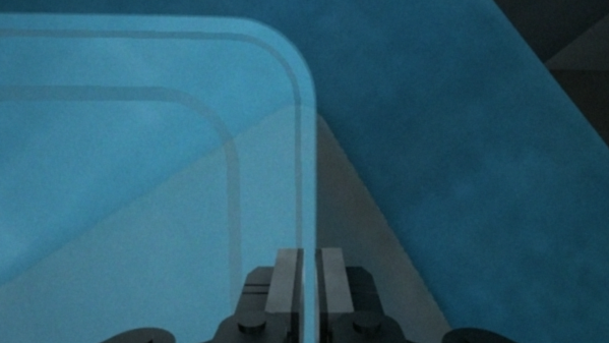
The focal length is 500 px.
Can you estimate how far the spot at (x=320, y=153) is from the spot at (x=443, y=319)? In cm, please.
Best guess: 8.3 centimeters.

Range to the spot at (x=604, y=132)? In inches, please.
Looks like 19.7 inches.

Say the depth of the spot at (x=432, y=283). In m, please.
It's about 0.195 meters away.

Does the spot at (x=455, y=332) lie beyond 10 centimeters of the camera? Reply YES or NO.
NO

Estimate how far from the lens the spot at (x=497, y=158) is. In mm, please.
Estimated at 185 millimeters.

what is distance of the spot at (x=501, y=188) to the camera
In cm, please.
Roughly 18.7 centimeters.

